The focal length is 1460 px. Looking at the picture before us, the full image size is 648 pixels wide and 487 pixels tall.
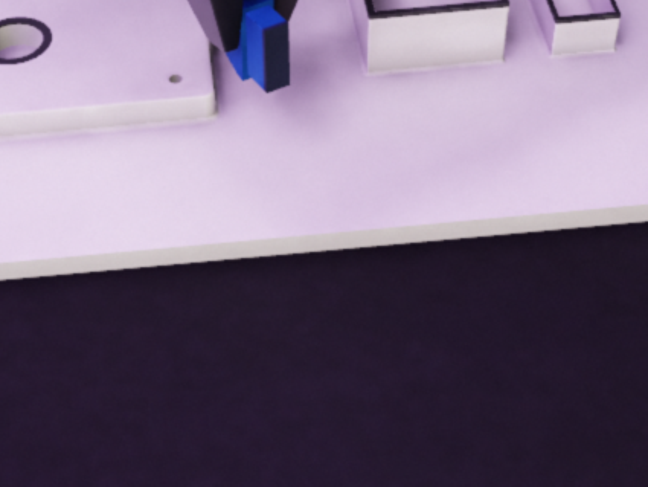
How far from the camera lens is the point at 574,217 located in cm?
37.9

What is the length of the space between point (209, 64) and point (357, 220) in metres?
0.067

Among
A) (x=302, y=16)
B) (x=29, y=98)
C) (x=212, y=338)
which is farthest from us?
(x=302, y=16)

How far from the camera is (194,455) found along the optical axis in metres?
0.330

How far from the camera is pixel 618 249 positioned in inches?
14.83

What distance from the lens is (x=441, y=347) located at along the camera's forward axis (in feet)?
1.160

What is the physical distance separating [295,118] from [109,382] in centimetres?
9.9

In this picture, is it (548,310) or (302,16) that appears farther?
(302,16)

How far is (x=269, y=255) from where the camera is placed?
1.229 ft

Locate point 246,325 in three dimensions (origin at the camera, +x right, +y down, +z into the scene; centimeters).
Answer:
(-1.9, 2.0, 35.8)

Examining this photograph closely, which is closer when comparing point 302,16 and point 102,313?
point 102,313

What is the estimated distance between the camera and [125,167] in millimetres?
390

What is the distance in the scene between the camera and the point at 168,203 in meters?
0.379

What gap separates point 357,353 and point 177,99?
0.303 feet

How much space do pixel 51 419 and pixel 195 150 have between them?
9.2cm

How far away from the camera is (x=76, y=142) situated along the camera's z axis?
0.397m

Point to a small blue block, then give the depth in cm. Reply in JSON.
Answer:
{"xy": [253, 58], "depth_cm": 36.3}

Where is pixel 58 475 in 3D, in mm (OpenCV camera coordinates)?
(-60, 52, 326)
